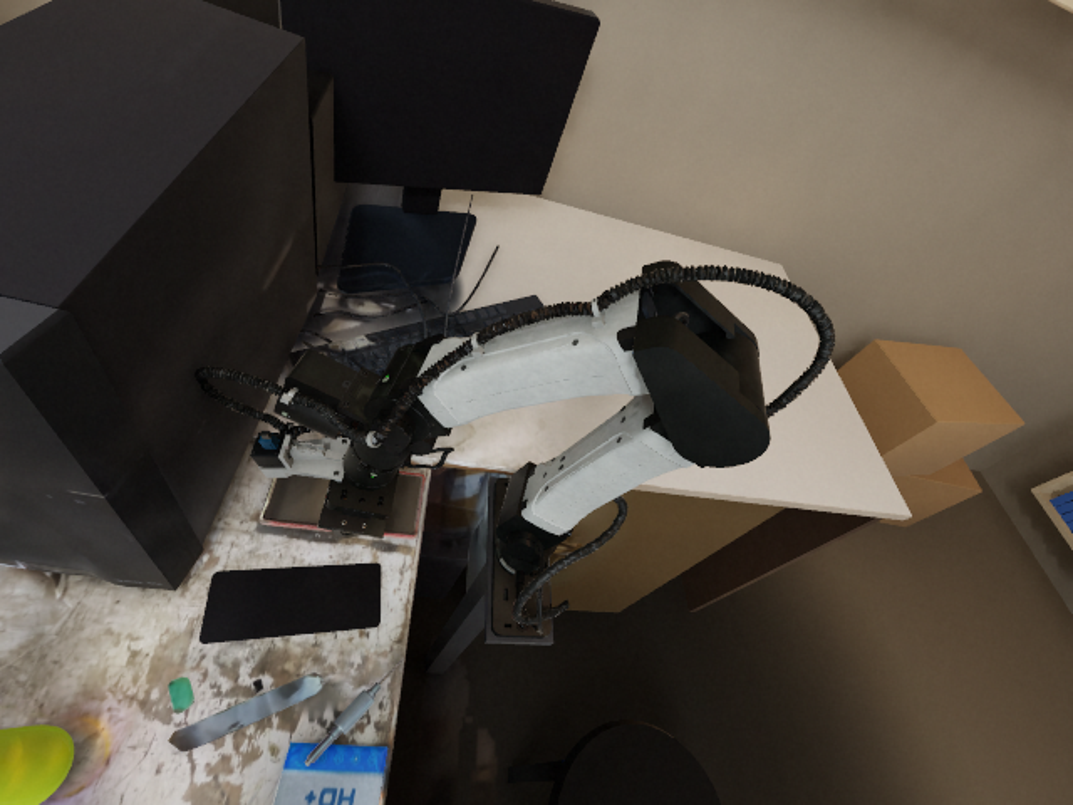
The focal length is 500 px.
For a two-finger grasp, how wide is the flat black rectangle near <260, 616>? Use a full sentence.
=> For the flat black rectangle near <260, 616>, the width is 7.1 cm.
Say the depth of the metal blade near <220, 728>. Use a full sentence.
=> Seen from the camera, the metal blade near <220, 728> lies at a depth of 46.1 cm.
